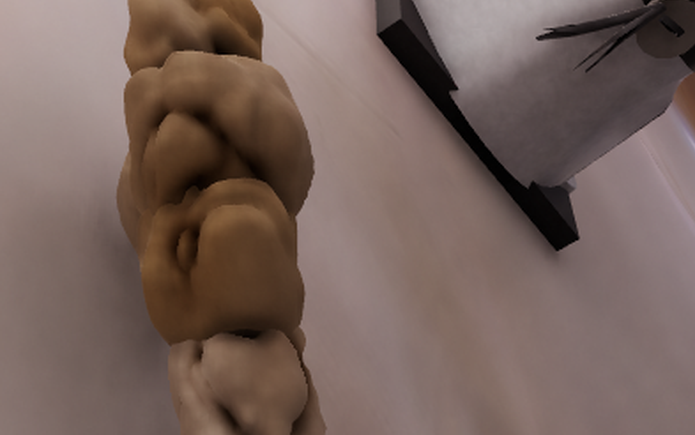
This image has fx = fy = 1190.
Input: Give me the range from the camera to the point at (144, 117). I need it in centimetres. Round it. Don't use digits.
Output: twenty-six centimetres
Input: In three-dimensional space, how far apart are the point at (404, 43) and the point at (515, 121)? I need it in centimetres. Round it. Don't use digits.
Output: seven centimetres
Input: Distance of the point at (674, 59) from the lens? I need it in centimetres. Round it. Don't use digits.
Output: sixty centimetres
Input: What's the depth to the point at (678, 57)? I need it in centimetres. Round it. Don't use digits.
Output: sixty centimetres
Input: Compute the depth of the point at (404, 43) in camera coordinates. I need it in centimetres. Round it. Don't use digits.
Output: fifty-nine centimetres
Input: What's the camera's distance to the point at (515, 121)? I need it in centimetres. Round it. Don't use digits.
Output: sixty-one centimetres
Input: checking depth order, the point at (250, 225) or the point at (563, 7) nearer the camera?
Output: the point at (250, 225)
